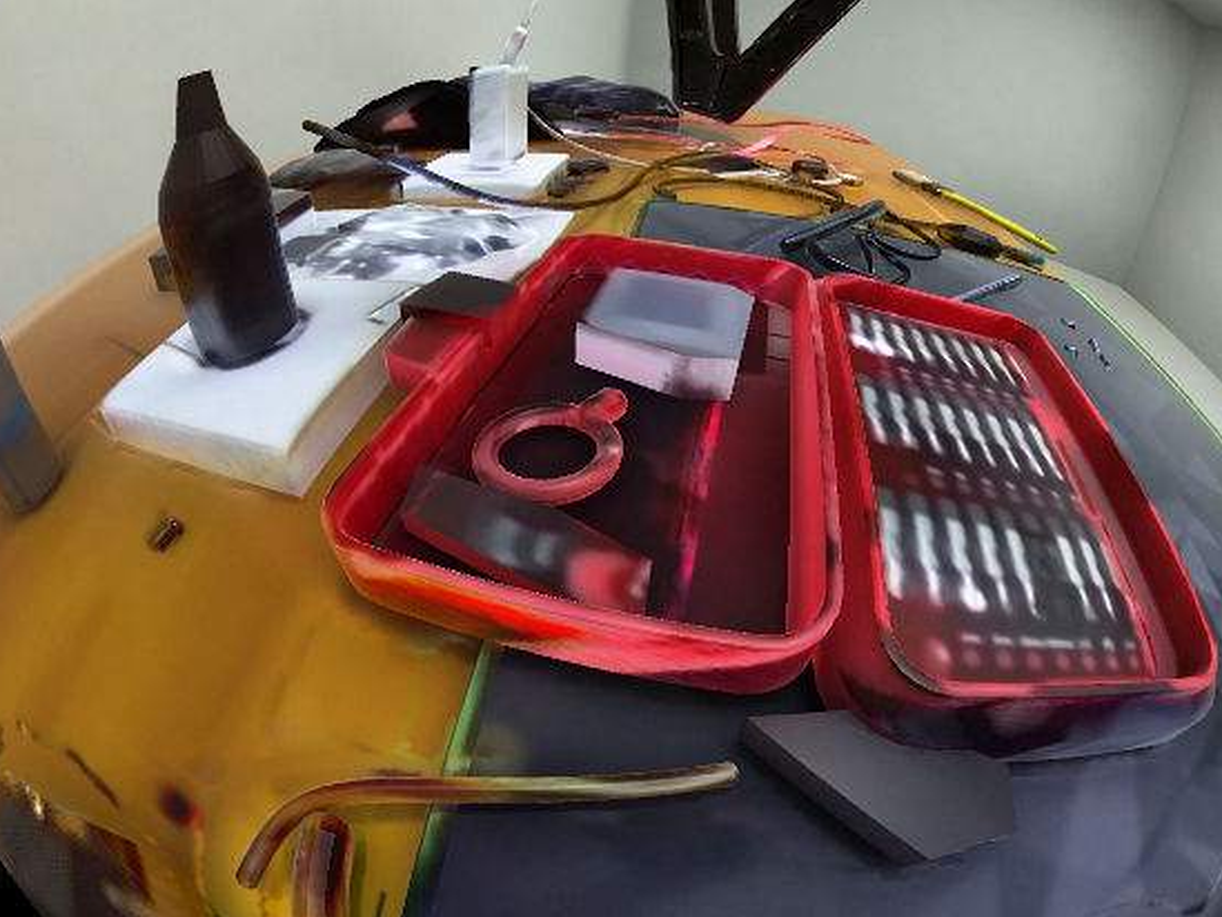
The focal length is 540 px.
What's the grasp width for the small white box at pixel x=637, y=323? Answer in cm.
About 4.8 cm
Is the red ring at pixel x=562, y=490's width under 9 cm?
Yes
Which has the lower depth value, the small white box at pixel x=637, y=323 or the white box at pixel x=297, y=399?
The white box
